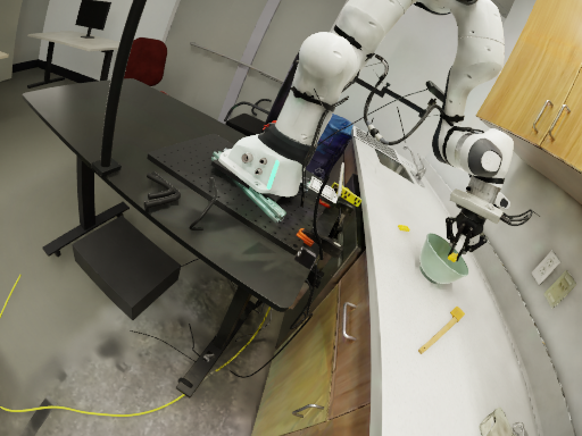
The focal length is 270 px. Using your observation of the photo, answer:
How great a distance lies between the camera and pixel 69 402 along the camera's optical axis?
605mm

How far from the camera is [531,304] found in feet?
2.02

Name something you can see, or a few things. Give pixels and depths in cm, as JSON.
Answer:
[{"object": "light green bowl", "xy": [432, 251], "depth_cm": 62.4}, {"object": "spatula", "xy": [460, 313], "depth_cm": 59.3}]

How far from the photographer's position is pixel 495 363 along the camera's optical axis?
1.623ft

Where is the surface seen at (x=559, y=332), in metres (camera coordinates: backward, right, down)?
(-0.458, 0.808, 0.344)

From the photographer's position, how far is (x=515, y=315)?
0.66 m

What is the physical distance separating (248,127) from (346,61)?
189.5 centimetres

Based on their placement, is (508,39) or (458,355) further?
(508,39)

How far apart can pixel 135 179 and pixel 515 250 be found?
4.202 ft

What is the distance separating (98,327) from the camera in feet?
3.00

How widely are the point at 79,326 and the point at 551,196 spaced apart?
6.679 ft

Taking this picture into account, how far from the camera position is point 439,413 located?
334mm

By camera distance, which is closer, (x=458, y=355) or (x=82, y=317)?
(x=458, y=355)

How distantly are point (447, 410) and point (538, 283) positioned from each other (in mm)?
641

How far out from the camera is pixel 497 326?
0.65 metres

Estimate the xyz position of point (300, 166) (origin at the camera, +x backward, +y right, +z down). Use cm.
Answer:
(-62.2, 2.3, -12.2)

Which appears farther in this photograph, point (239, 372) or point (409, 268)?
point (239, 372)

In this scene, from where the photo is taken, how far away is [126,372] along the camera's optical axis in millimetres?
840
